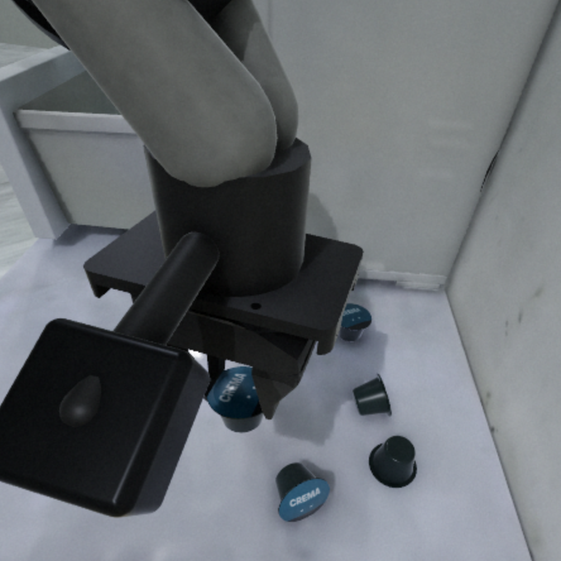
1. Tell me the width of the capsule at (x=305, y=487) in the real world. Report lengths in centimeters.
roughly 3.8 cm
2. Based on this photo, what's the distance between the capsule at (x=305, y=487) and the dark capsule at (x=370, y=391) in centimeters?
approx 10.1 cm
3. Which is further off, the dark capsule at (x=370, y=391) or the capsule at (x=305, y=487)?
The dark capsule, it's more distant.
